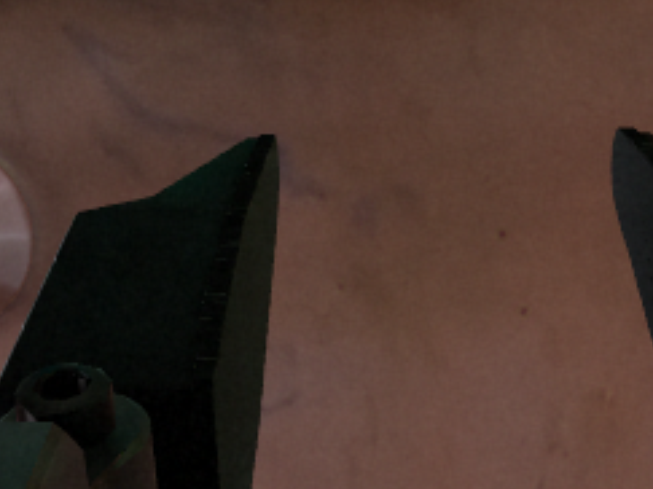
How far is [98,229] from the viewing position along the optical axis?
3.92 inches

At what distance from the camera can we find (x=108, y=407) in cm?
7.2

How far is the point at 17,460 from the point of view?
0.193ft

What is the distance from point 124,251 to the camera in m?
0.096

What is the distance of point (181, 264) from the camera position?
0.094m

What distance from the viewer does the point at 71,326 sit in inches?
3.39

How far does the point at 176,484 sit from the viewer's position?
82 millimetres

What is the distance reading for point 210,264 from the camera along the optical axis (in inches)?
3.69
